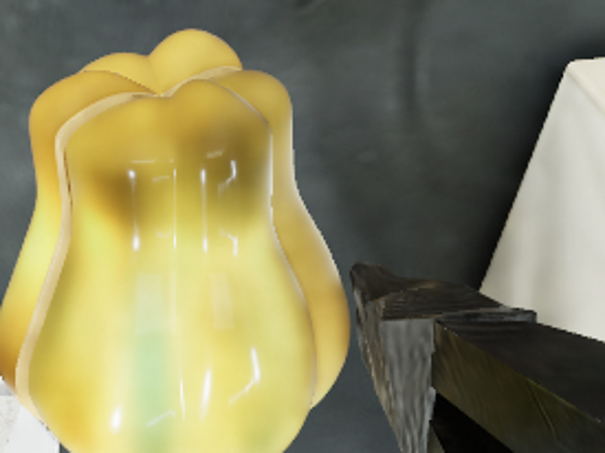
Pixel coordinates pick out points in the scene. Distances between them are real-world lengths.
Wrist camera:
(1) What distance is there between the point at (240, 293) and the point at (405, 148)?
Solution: It comes to 4.9 in.
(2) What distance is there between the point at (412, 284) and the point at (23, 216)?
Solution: It comes to 4.4 in.
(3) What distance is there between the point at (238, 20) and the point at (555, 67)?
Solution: It comes to 3.0 in.
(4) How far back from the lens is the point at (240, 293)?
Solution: That's 4.8 in.
